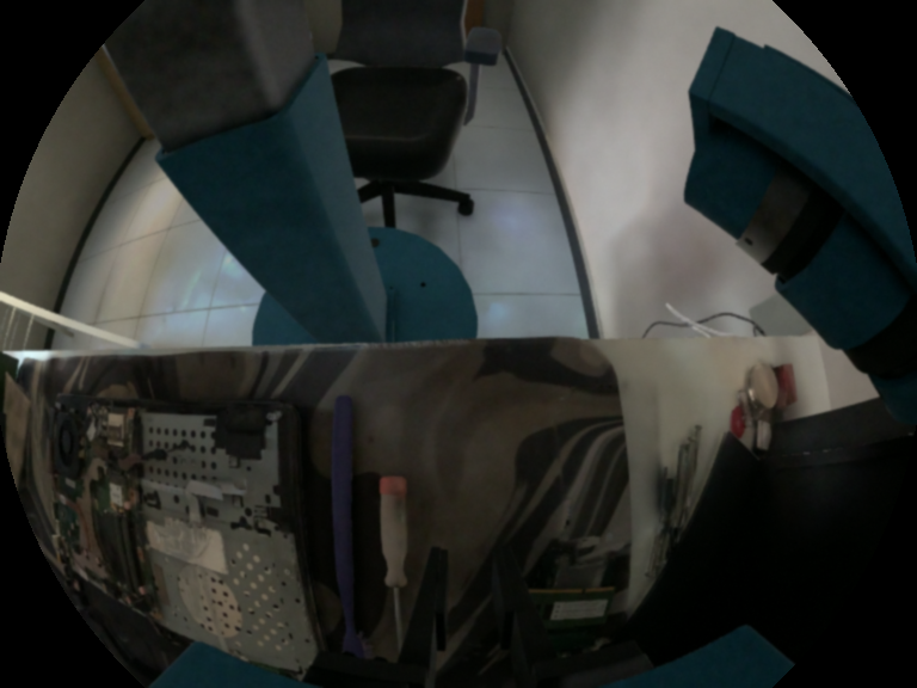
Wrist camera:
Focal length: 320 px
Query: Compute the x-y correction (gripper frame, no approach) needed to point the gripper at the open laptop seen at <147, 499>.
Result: 23.5 centimetres left, 1.7 centimetres down.
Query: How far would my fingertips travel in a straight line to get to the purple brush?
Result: 11.0 centimetres.
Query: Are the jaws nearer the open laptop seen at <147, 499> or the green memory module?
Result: The green memory module.
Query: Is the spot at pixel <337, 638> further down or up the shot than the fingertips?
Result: Down.
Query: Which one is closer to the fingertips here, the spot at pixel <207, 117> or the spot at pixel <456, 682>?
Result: The spot at pixel <456, 682>.
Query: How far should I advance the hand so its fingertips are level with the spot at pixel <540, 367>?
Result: 8.2 centimetres.
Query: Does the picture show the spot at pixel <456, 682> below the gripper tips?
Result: Yes.
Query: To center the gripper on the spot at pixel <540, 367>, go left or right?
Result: Right.
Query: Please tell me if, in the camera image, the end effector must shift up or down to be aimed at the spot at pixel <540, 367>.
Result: Up.
